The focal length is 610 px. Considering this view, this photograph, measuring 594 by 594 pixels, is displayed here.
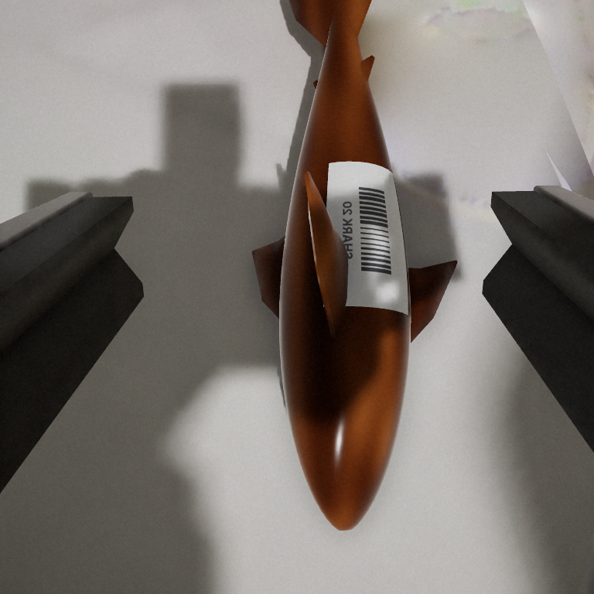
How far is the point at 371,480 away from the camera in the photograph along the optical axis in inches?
6.15

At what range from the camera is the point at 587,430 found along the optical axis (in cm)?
6.9

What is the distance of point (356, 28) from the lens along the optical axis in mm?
194

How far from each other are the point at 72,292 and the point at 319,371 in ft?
0.249

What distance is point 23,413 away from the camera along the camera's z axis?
70 millimetres

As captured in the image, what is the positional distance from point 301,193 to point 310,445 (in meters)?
0.070

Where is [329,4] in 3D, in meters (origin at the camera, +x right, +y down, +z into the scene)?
(0.011, -0.097, 0.200)

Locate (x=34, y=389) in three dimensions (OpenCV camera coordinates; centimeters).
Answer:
(-3.2, 1.1, 7.4)

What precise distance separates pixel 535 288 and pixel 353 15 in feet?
0.442

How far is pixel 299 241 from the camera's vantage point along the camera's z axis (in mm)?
168

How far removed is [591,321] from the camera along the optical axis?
0.078 m

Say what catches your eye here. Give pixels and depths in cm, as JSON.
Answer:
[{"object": "brown wooden shark", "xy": [363, 272], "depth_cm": 15.8}]

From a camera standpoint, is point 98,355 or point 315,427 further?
point 315,427

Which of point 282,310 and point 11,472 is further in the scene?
point 282,310

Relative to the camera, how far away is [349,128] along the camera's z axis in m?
0.175

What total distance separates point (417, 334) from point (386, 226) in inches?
1.48

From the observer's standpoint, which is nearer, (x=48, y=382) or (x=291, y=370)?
(x=48, y=382)

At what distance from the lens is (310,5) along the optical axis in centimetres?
20.6
